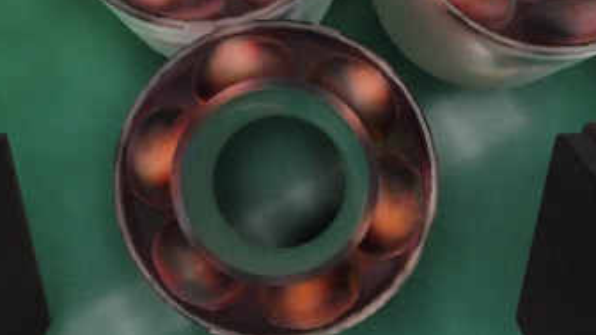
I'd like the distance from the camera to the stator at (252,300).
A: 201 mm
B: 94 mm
B
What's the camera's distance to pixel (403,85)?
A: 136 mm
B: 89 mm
B
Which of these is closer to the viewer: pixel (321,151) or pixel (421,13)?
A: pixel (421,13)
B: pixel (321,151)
A
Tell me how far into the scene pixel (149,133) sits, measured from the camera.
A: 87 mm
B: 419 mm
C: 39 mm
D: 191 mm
A
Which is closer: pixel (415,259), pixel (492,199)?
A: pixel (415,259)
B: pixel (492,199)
A
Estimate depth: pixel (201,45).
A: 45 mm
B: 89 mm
B
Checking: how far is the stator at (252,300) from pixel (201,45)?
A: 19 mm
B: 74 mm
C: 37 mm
C
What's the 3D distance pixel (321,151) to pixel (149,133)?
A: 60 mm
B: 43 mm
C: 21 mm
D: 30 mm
B
